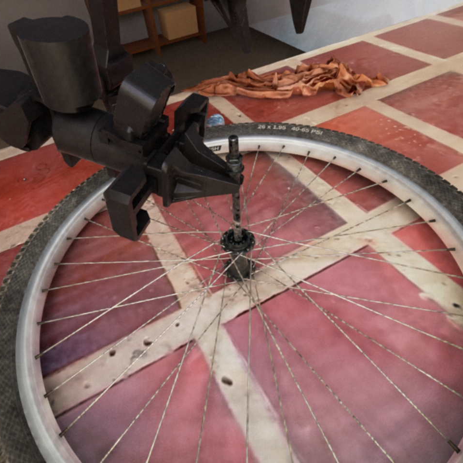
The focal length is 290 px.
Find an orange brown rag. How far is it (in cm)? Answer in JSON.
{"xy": [290, 86], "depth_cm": 70.5}
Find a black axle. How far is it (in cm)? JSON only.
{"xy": [234, 168], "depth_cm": 27.6}
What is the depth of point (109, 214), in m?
0.254
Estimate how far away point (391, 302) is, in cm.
36.7
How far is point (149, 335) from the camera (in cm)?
37.3
